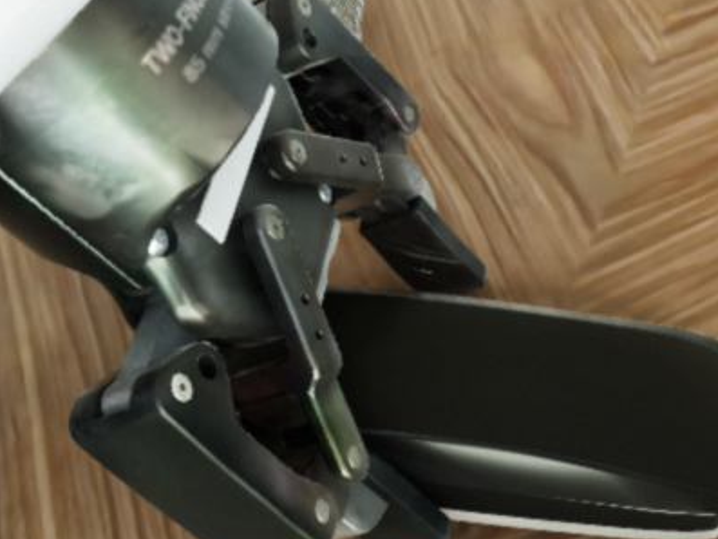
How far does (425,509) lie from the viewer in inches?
12.18

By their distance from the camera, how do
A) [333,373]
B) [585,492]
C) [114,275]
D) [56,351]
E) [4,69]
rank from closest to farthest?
[4,69] < [114,275] < [333,373] < [585,492] < [56,351]

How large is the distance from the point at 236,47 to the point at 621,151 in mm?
205

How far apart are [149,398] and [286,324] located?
0.151 ft

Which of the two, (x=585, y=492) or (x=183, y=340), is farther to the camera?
(x=585, y=492)

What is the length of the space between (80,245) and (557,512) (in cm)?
14.2

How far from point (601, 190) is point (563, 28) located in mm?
84

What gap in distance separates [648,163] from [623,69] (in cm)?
4.8

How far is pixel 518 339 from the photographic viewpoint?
33.1cm

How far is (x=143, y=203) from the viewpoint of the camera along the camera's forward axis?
251mm

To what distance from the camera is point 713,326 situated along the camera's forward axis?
0.377 meters

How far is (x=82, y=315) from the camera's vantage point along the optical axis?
386 mm

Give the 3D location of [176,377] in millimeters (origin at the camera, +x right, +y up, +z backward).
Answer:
(-37, -22, -249)

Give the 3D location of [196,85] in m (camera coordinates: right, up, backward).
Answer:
(-0.033, 0.037, -0.248)

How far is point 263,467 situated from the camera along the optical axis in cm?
26.2

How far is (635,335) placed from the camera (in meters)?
0.336

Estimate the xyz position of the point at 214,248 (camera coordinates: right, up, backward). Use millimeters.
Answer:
(-32, 5, -273)

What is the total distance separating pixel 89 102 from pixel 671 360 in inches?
6.90

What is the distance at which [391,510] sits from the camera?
1.002 ft

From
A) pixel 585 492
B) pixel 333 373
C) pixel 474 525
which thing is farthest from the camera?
pixel 474 525

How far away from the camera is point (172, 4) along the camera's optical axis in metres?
0.244

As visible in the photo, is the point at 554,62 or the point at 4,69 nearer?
the point at 4,69
